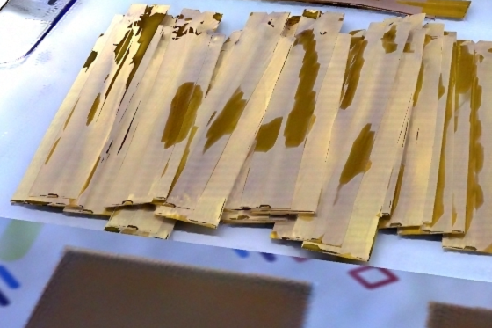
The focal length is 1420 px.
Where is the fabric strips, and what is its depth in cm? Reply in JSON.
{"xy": [308, 97], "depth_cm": 78.6}
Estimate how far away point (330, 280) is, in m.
0.642
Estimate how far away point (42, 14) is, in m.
0.912
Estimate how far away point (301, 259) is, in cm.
65.7
